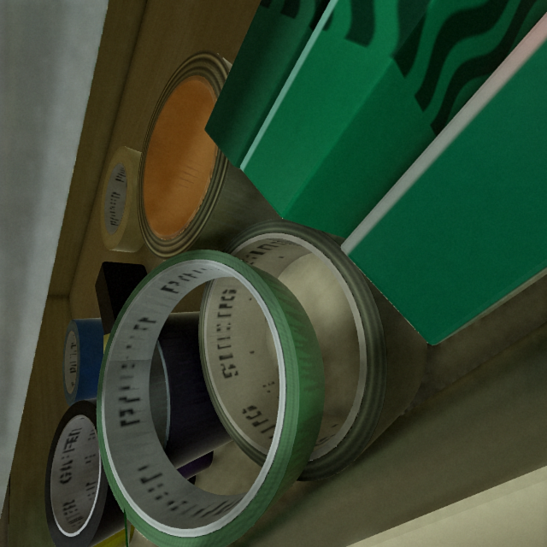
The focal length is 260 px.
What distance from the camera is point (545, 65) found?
29 millimetres

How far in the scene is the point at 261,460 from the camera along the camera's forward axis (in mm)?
96

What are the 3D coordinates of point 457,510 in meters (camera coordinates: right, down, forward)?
(0.015, 0.020, 0.022)

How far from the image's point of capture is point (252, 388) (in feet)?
0.42

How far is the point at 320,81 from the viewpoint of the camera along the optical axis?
4.7cm

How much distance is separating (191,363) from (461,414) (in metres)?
0.11

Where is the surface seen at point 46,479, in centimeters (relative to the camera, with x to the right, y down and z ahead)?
(-19.7, 17.8, 22.7)

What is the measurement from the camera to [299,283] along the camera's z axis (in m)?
0.14

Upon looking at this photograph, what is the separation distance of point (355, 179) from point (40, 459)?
545mm

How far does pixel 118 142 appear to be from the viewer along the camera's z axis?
1.260 feet

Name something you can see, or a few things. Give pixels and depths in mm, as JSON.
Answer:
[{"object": "green tape roll", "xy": [130, 437], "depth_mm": 104}, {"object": "green carton", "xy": [280, 51], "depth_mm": 52}]

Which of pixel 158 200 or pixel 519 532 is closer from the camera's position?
pixel 519 532

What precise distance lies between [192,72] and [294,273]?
0.11m

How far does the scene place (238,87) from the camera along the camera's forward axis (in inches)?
2.43

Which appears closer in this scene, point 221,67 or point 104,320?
point 221,67

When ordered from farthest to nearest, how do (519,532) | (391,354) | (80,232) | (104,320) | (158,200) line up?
(80,232), (104,320), (158,200), (391,354), (519,532)

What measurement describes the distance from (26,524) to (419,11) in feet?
1.81

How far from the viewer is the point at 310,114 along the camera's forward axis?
0.05 meters
